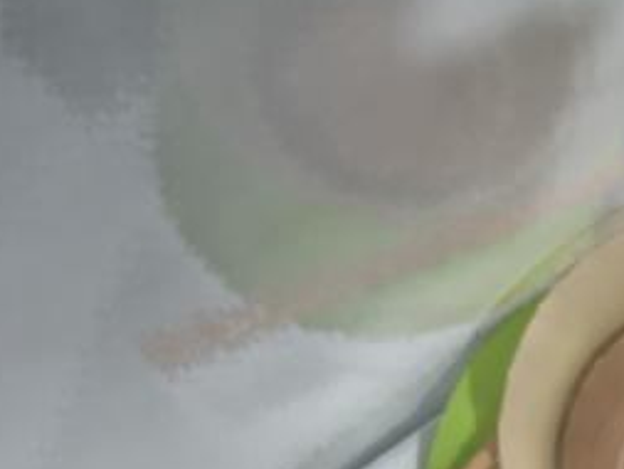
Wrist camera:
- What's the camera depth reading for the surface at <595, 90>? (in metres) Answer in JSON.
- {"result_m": 0.325}
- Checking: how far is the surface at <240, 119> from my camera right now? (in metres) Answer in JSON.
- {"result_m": 0.227}
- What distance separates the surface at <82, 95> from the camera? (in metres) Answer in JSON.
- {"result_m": 0.193}
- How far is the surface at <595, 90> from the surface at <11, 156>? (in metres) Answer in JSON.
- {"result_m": 0.178}
